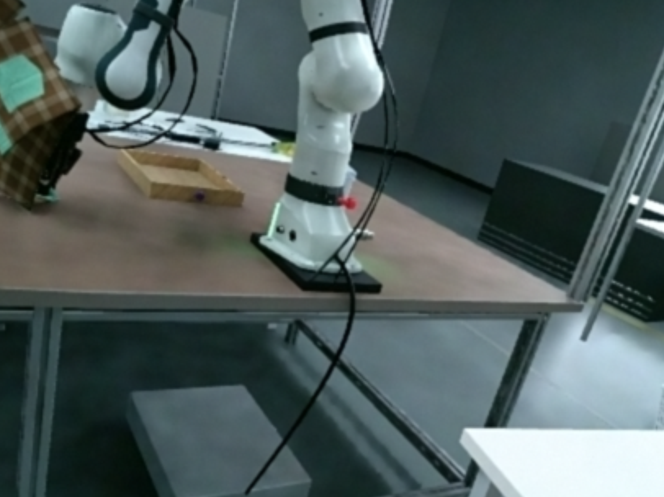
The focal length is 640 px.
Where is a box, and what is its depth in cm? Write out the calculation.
Position in the image: (205, 183)
Opposite edges: (126, 171), (240, 188)
Span in the image = √((240 - 126)² + (188 - 171)²) = 115 px
Physical span ≈ 28.8 cm
Depth = focal length · physical span / span in the image = 640 · 28.8 / 115 = 160.3 cm
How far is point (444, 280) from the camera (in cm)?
141.9
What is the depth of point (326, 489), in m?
1.80
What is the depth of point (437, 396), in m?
2.50
